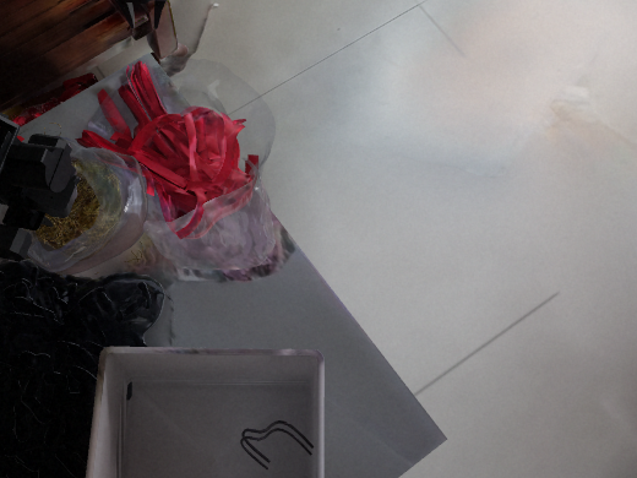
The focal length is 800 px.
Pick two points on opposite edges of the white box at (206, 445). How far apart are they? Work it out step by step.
Physical size: about 28.1 cm
Opposite edges: (89, 443), (323, 447)
Size in the image = sqrt((323 - 89)^2 + (447 - 443)^2) = 234 px
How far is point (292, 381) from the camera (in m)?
1.135
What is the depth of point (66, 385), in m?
1.125
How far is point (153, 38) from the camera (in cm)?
183.1
